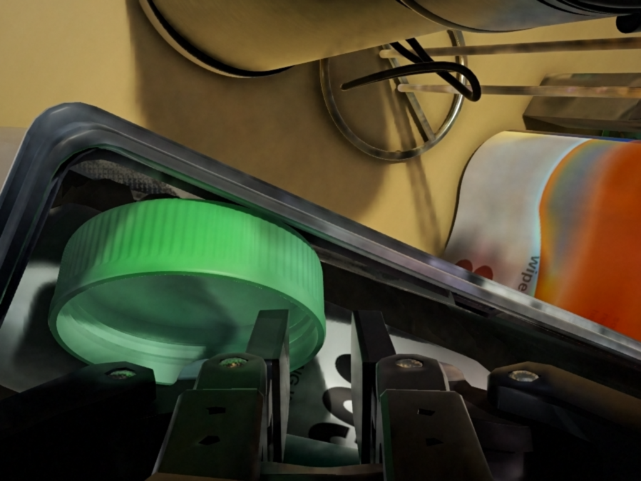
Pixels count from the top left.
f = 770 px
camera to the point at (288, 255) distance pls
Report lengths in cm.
15.9
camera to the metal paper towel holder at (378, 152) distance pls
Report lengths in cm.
58.3
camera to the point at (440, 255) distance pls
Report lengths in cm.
64.6
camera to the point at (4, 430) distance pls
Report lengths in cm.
10.5
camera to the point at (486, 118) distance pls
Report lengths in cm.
64.3
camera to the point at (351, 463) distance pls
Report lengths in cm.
16.5
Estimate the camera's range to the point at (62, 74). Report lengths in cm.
47.1
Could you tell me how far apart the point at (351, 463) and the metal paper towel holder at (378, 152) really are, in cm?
43.5
